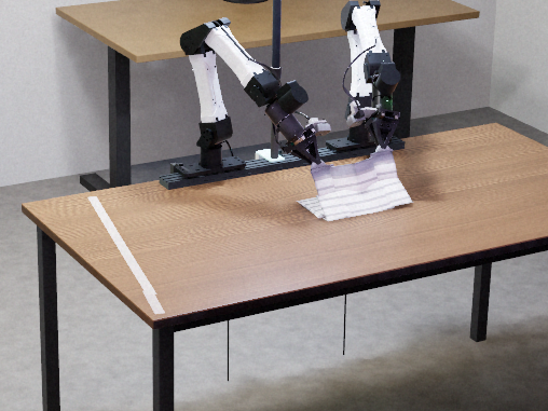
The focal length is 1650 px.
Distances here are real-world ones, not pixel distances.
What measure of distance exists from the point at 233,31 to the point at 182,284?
7.623ft

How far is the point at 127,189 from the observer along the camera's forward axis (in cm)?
461.7

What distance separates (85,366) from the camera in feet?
17.071

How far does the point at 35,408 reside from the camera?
4.940m

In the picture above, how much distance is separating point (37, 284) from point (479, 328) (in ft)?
5.095

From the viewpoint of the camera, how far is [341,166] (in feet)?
14.741

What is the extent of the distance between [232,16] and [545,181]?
2005 millimetres

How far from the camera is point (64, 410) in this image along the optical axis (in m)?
4.931

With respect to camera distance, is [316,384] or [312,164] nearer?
[312,164]

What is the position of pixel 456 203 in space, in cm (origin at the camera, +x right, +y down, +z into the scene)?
(50.6, -0.6, 457.2)

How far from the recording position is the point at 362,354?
5.324 metres

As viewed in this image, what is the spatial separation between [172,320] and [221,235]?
50.9 centimetres

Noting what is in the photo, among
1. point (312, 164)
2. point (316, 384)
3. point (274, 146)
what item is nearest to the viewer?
point (312, 164)

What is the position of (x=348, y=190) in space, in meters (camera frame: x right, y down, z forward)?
(0.204, -0.041, 4.493)

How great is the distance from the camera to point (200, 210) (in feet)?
14.686

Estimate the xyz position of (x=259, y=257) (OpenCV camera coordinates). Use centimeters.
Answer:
(-3.7, 13.1, 418.7)

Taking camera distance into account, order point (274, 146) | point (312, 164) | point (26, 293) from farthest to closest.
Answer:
point (26, 293), point (274, 146), point (312, 164)

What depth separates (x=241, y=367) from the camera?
5.220m

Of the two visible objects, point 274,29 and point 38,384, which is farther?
point 38,384

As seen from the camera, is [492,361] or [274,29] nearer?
[274,29]

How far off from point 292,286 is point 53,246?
2.678 ft

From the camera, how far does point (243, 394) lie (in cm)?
505.1

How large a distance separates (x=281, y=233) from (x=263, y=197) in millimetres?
262
